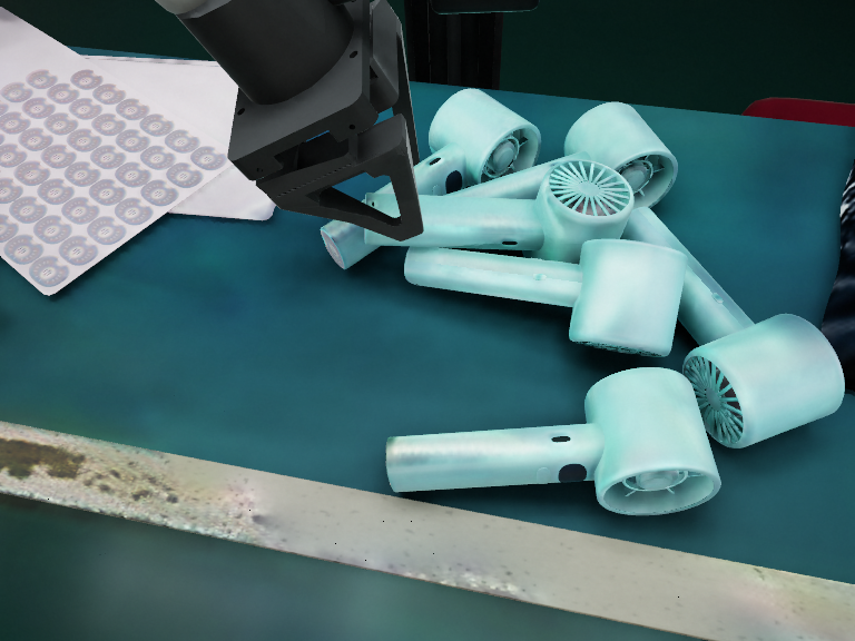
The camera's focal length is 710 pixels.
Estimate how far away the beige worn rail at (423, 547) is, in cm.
33.6
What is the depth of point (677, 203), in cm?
46.3
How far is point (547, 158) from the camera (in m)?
0.491
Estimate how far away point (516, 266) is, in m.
0.383
